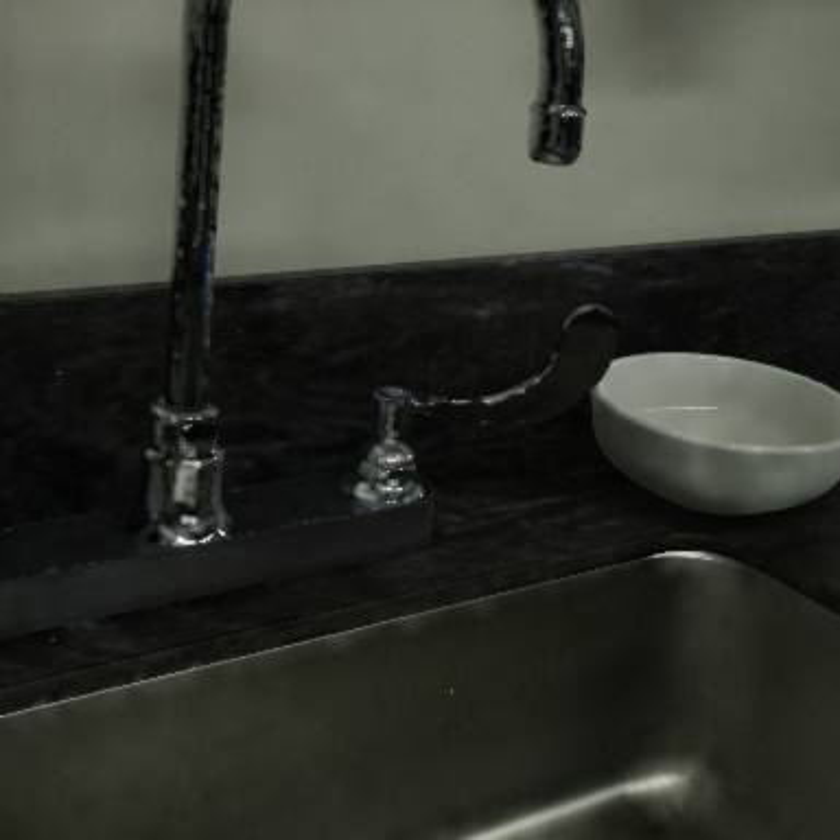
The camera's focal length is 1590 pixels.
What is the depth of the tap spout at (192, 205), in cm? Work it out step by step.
True size ~ 1.7 cm
Endpoints: (173, 204), (218, 207)
Size in the image = sqrt((218 - 173)**2 + (207 - 204)**2) = 45 px
Depth = focal length * true size / size in the image = 1590 * 1.7 / 45 = 60.1 cm
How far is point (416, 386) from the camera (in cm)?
78.9
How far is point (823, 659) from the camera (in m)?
0.739
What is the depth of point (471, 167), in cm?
77.8
